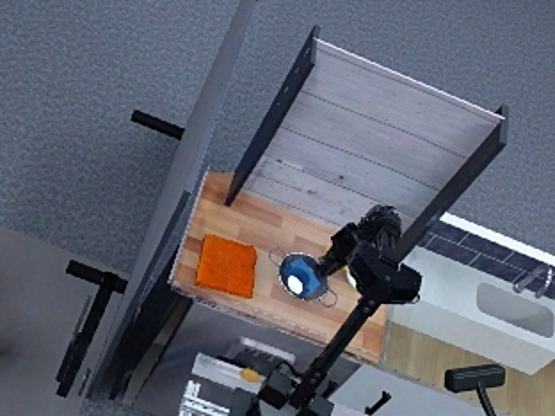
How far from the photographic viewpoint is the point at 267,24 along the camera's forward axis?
9.633 feet

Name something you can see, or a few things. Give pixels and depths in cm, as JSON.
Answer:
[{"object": "orange cloth", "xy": [219, 271], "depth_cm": 163.0}, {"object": "silver metal bowl", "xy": [294, 287], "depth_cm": 163.5}]

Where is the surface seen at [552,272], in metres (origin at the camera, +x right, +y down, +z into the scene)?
(0.511, 0.120, 1.751)

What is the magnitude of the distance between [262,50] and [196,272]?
4.534 feet

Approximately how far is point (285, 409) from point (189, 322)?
0.348m

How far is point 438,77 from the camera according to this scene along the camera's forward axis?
3.078m

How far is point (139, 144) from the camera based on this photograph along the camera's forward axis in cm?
249.8

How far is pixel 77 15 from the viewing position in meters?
2.677

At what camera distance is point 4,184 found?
7.498 feet

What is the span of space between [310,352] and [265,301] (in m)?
0.149

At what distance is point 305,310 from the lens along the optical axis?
5.451 ft

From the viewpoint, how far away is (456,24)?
3269mm

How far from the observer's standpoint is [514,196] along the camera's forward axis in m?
2.892

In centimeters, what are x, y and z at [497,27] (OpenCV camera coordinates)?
(78.5, -64.6, 334.0)
